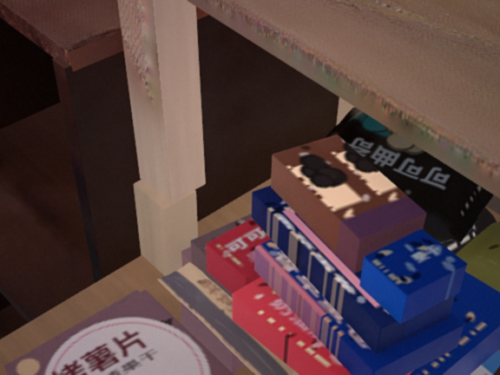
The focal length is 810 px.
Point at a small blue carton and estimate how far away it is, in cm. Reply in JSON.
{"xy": [394, 273], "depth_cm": 47.2}
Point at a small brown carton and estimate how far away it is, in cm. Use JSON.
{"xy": [364, 224], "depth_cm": 50.0}
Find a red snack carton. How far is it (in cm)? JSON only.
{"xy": [269, 321], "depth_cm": 54.9}
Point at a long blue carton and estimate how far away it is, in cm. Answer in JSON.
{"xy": [341, 349], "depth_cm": 50.8}
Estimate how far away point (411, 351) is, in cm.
49.3
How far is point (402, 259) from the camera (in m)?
0.48
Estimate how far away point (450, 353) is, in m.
0.56
